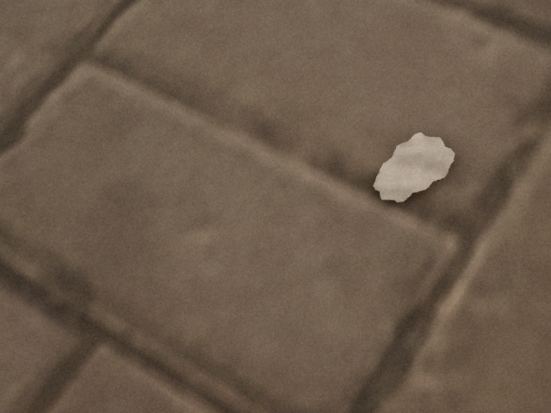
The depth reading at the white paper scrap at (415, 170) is fourteen inches.
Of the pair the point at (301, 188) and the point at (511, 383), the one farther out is the point at (301, 188).
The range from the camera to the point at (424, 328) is thirteen inches.
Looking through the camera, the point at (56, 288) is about fourteen inches away.
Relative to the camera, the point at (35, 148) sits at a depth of sixteen inches.
